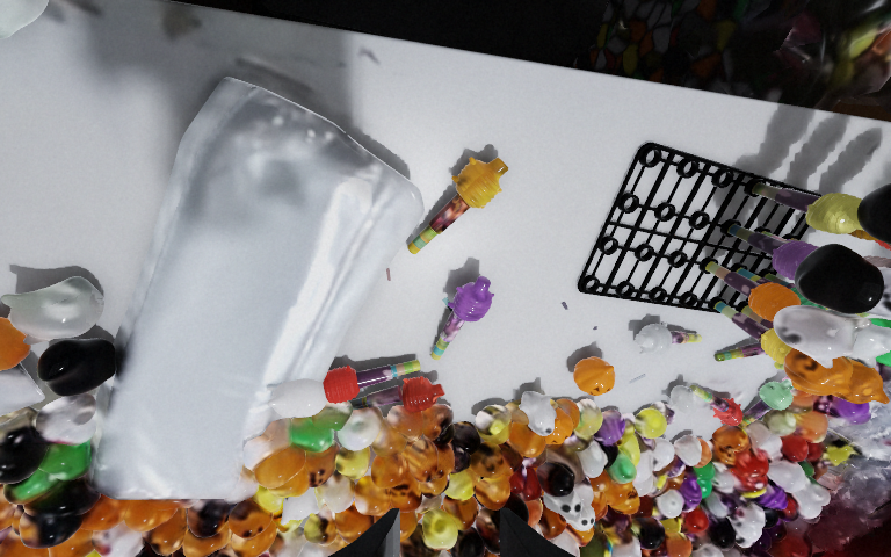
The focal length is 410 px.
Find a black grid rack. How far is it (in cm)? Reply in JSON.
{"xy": [643, 153], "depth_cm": 29.3}
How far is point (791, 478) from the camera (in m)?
0.470
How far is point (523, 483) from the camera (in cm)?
38.2
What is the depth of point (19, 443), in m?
0.260
